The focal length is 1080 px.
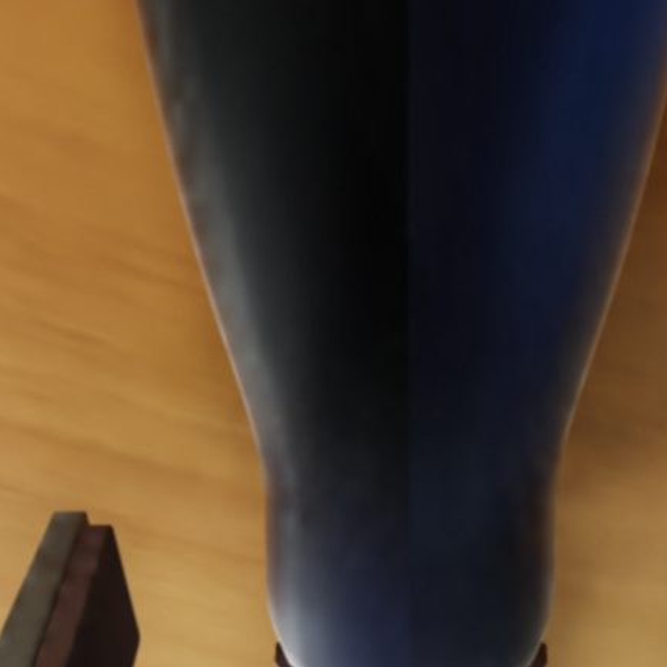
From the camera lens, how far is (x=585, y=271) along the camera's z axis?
0.07 meters

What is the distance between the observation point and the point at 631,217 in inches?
2.78

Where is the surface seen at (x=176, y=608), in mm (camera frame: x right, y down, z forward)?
(-24, 42, 163)

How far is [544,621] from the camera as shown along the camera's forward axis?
0.379ft

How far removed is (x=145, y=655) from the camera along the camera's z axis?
0.17 metres

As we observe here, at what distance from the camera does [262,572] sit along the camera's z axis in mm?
155

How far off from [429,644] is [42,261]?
5.6 centimetres

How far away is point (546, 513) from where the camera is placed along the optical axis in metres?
0.10

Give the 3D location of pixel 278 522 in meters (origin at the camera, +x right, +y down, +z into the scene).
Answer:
(-0.005, 0.018, 0.101)

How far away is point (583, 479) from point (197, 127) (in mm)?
90

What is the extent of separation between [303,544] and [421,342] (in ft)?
0.12

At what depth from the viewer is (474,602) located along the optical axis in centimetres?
10.1

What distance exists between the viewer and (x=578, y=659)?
0.555 feet

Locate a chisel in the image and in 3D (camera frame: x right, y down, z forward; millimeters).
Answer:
[435, 208], at (6, -7, 60)
